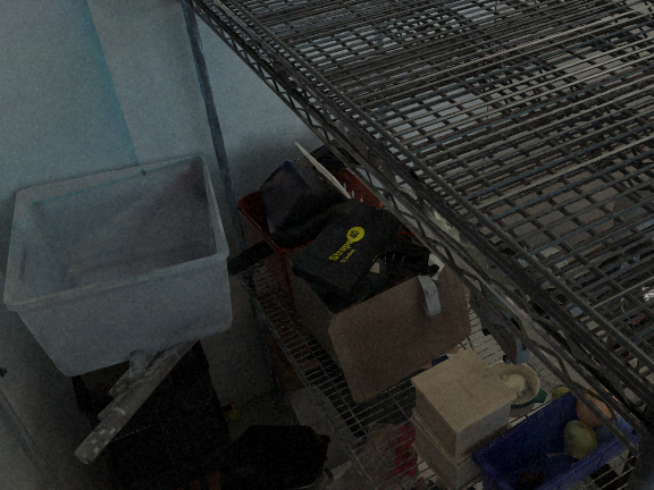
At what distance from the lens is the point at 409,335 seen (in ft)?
5.25

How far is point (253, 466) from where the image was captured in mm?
1865

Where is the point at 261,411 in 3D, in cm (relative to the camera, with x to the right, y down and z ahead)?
(-23.3, 59.8, 245.9)

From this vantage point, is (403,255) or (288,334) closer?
(403,255)

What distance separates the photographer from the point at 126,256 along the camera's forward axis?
1854 millimetres

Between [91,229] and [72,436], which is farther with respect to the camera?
[72,436]

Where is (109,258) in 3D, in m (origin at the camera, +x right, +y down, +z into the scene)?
(-0.575, 0.035, 1.839)

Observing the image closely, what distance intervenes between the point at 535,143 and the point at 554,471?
914 mm

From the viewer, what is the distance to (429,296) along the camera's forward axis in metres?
1.57

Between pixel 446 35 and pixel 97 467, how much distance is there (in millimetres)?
1759

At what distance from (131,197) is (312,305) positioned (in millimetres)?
571

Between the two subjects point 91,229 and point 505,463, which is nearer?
point 505,463

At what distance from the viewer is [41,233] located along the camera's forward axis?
171.7 cm

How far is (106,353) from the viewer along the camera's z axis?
155.0cm

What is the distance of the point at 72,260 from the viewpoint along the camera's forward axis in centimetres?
180.2

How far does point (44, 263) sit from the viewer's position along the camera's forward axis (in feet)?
5.49
